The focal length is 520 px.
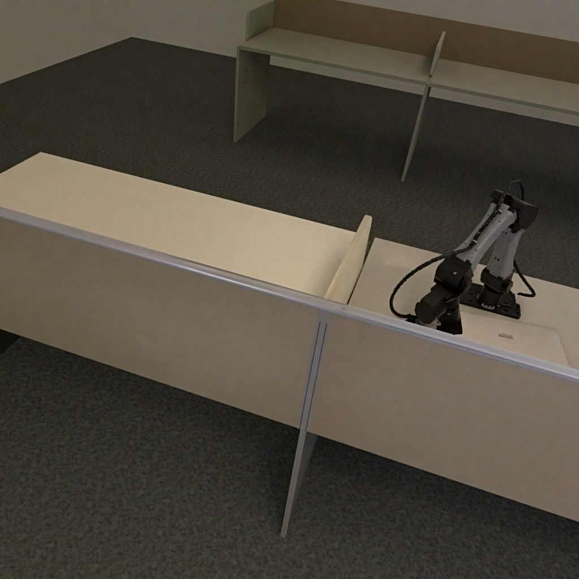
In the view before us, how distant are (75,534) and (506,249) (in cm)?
160.3

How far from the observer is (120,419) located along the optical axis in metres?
2.04

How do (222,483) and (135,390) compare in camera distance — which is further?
(135,390)

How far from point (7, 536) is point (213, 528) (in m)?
0.65

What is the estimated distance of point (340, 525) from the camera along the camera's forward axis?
179.3cm

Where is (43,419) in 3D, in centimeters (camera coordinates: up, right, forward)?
(-50.7, -95.7, 200.3)

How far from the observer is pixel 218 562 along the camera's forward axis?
1.66 metres

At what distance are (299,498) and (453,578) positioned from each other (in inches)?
22.11

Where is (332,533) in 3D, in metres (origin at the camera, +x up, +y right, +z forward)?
(-0.837, 0.148, 1.769)

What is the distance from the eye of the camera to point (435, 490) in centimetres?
193.7

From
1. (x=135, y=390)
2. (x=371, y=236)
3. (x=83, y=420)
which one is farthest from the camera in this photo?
(x=371, y=236)

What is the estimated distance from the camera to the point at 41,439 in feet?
6.36

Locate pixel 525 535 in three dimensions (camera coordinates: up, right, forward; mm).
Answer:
(-875, 840, 1835)

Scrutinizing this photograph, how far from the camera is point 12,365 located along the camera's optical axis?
7.207ft

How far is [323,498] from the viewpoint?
186.6 cm

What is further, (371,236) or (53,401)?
(371,236)

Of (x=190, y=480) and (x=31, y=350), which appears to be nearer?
(x=190, y=480)

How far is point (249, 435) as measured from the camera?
2.04 metres

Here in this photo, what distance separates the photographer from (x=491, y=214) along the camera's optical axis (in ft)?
4.20

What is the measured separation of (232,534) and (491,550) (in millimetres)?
891

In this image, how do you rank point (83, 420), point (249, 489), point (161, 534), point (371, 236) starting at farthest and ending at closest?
point (371, 236)
point (83, 420)
point (249, 489)
point (161, 534)

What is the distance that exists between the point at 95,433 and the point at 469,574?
4.663ft

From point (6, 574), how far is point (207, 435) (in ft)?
2.51
